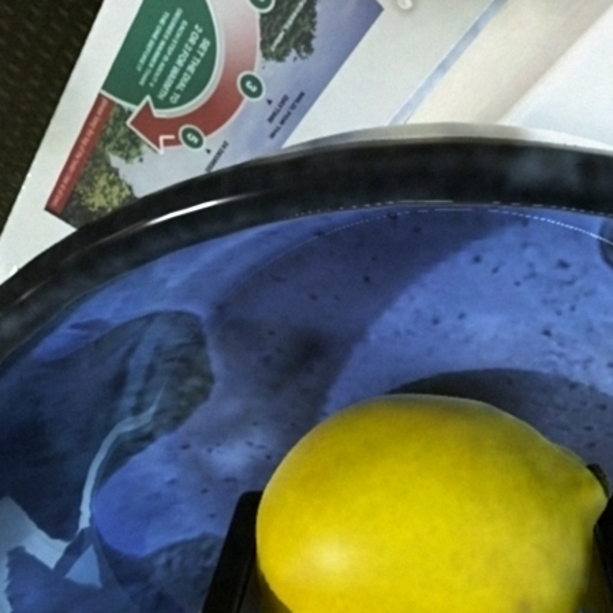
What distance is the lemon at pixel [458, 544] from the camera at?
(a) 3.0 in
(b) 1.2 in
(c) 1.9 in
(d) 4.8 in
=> (a) 3.0 in
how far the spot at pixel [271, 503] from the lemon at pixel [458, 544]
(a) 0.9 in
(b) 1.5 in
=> (b) 1.5 in
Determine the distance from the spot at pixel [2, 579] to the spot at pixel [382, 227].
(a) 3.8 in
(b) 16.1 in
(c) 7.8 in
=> (a) 3.8 in
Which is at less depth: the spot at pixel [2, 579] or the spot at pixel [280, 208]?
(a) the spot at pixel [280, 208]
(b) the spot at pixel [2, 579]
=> (a) the spot at pixel [280, 208]
